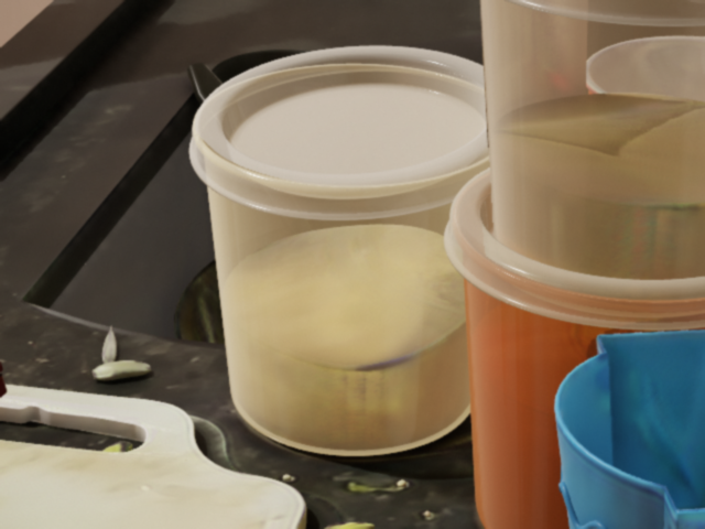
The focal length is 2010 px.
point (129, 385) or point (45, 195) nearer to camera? Point (129, 385).
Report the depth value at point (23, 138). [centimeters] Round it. Around 111 cm.
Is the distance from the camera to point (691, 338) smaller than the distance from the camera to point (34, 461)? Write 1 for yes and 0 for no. 1
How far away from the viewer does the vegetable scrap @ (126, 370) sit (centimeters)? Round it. Around 87 cm.
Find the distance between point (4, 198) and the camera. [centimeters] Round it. Around 104 cm.
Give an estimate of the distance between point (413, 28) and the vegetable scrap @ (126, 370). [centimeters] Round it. Around 47 cm.
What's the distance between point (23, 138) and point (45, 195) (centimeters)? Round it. Around 8 cm.
